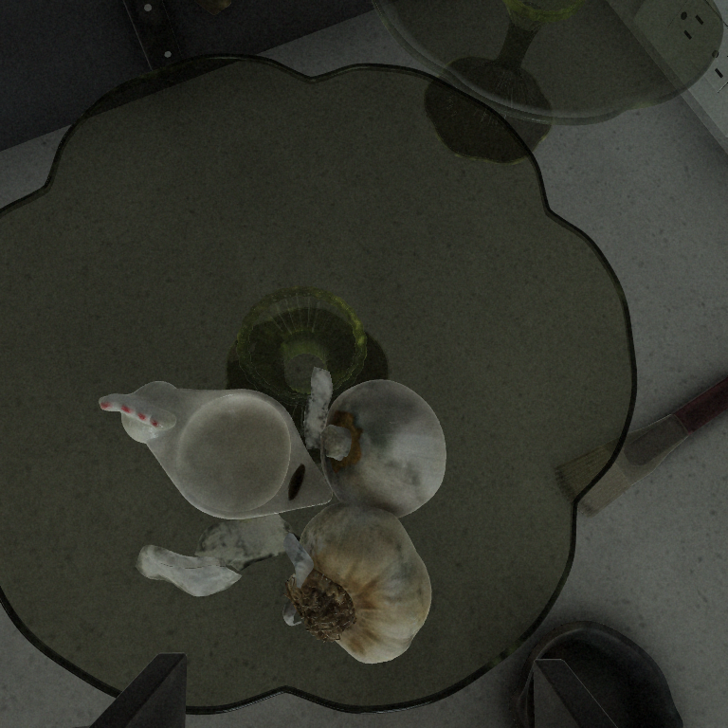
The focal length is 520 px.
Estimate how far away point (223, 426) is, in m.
0.209
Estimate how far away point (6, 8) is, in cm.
29.8
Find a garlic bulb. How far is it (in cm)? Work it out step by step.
Position in the image: (356, 580)
Opposite edges: (283, 540), (428, 614)
Apparent span = sqrt((428 - 283)^2 + (614 - 540)^2) = 163 px
True span ≈ 5.6 cm
Depth = focal length * true span / apparent span = 520 * 5.6 / 163 = 17.9 cm
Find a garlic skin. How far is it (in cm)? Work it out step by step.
Position in the image: (245, 545)
Opposite edges: (209, 526), (228, 587)
Apparent span = sqrt((228 - 209)^2 + (587 - 526)^2) = 64 px
True span ≈ 2.6 cm
Depth = focal length * true span / apparent span = 520 * 2.6 / 64 = 21.1 cm
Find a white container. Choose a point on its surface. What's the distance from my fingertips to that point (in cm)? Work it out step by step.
Where the fingertips would meet: at (364, 672), depth ≈ 14.0 cm
White container: at (237, 470), depth ≈ 21.1 cm
Ahead = object depth - fingertip depth = 21.1 - 14.0 = 7.1 cm
Right of the fingertips ≈ -5.2 cm
Down from the fingertips ≈ -4.0 cm
Total distance = sqrt(ahead^2 + right^2 + down^2) = sqrt(7.1^2 + (-5.2)^2 + (-4.0)^2) = 9.7 cm
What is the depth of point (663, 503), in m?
0.347
